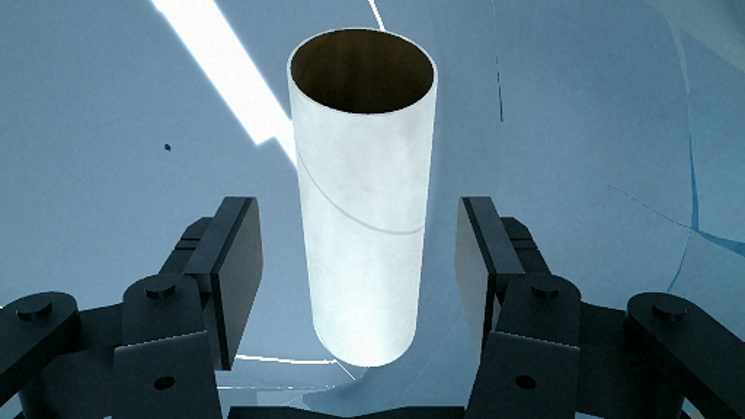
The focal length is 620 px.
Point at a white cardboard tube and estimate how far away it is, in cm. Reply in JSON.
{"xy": [364, 77], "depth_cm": 18.9}
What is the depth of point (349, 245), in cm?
17.9
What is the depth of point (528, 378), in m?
0.077
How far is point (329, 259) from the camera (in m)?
0.188
